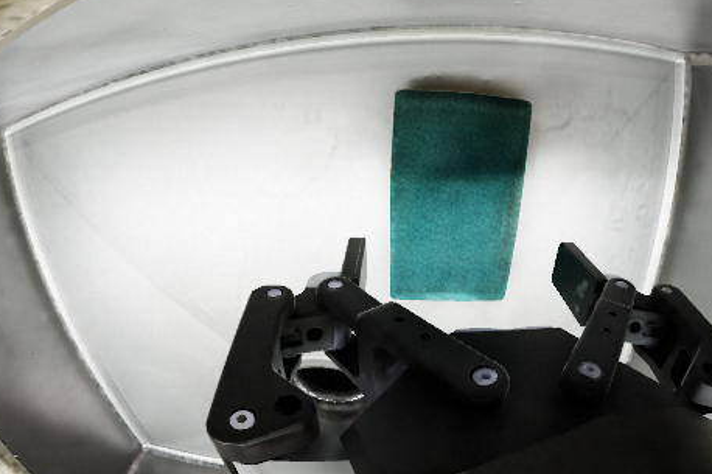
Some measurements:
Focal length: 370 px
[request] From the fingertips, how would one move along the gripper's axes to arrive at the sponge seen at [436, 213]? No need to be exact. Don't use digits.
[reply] Left one centimetre, up one centimetre and forward three centimetres
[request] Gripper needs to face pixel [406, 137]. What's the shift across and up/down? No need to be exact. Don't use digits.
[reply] Left three centimetres and up five centimetres
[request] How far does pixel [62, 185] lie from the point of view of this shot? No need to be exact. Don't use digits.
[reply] Twenty centimetres
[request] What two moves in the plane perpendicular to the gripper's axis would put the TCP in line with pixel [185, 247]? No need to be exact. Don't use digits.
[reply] Left seventeen centimetres and down two centimetres
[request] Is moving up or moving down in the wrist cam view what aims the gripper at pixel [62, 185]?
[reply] Up
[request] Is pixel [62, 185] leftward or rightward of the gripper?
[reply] Left
